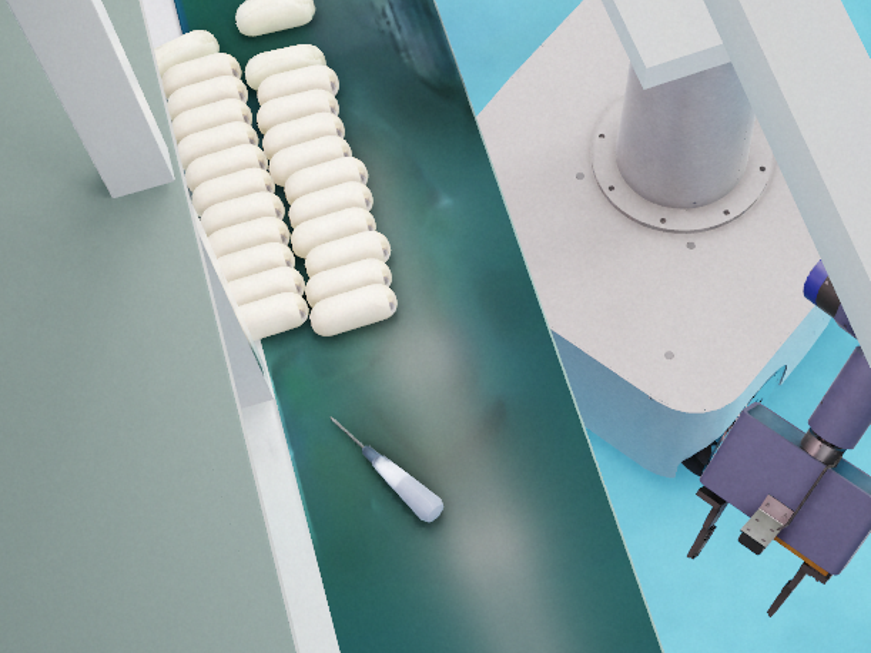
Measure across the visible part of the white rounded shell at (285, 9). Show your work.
Actual size ≈ 9.5 cm
Edge pixels: (235, 21), (313, 3)
Apparent size = √((313 - 235)² + (21 - 3)²) = 80 px
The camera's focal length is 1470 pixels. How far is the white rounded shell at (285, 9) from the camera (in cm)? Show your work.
Distance from the camera = focal length × actual size / apparent size = 1470 × 9.5 / 80 = 174.6 cm
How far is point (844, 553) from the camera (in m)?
1.313
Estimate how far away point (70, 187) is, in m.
1.159
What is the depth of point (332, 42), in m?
1.736
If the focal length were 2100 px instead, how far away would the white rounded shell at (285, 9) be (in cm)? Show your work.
Distance from the camera = focal length × actual size / apparent size = 2100 × 9.5 / 80 = 249.4 cm
